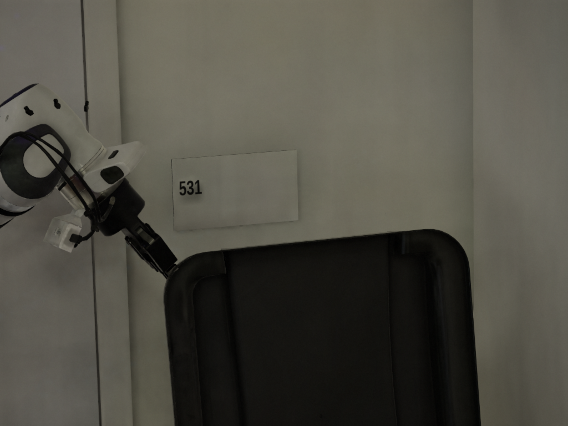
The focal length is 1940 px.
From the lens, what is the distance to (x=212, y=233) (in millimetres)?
3095

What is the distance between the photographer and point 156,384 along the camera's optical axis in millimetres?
3115

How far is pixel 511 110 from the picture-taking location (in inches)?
119.79

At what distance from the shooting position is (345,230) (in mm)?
3164

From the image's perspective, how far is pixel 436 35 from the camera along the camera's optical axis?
314.7 cm

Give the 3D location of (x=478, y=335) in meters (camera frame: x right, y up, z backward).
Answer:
(0.327, -0.206, -3.249)

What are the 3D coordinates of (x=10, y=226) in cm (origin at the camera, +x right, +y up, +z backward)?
(-42.1, -2.1, -298.3)

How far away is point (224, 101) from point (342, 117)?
20.0 cm

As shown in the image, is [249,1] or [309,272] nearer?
[309,272]

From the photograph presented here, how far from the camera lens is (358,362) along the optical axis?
2.807m

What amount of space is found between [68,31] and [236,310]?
1.732 feet

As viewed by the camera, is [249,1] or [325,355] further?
[249,1]

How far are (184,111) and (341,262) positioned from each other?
415 mm

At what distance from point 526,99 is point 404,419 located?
0.535 meters

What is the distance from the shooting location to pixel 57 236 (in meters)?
2.624

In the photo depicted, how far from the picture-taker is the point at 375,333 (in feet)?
9.241

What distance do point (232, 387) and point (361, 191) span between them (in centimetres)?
52.0

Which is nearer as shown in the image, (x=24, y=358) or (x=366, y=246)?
(x=366, y=246)

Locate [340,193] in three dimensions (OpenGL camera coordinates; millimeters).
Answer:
(91, 32, -3148)

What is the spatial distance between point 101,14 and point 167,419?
66.6 centimetres

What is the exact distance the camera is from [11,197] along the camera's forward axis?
256.6 centimetres
